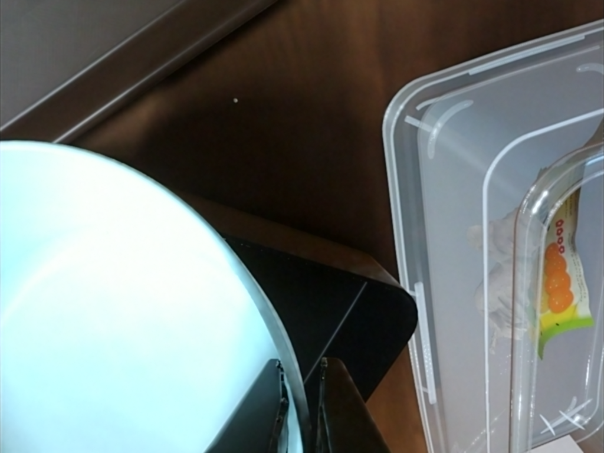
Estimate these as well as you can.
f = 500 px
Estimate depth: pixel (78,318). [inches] about 5.3 inches
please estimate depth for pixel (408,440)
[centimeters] about 36.0 centimeters
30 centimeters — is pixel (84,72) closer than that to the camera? yes
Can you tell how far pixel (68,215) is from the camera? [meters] about 0.123 meters
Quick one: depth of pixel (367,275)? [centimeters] about 21.9 centimeters
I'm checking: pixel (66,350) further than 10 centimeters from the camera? yes
